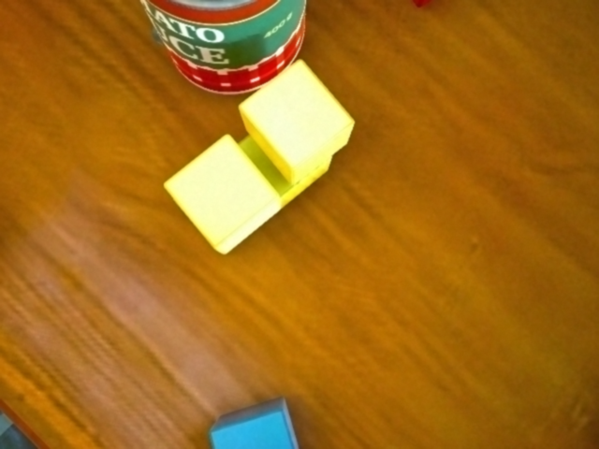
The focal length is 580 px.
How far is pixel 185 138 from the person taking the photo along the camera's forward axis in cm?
26.1

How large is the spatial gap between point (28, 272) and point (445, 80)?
205mm

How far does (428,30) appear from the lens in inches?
10.58

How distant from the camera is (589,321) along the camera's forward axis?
254 millimetres

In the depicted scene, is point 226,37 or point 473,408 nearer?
point 226,37

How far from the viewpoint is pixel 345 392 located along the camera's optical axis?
0.818 feet

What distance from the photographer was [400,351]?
0.252 meters

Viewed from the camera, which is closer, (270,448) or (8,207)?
(270,448)

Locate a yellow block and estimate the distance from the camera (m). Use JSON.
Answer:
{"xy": [218, 208], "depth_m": 0.199}

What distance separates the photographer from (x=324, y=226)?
0.845ft

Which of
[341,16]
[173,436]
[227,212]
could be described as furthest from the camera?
[341,16]

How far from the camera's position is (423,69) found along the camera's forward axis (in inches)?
10.49

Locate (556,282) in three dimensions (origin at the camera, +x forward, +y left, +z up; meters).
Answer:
(0.256, -0.113, -0.025)

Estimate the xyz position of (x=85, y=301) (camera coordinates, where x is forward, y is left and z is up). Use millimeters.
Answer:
(252, 93, -34)

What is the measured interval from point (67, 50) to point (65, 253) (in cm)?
9.3

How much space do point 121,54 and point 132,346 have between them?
0.132 meters

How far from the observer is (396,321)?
25.3cm

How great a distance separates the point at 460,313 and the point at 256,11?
0.497ft
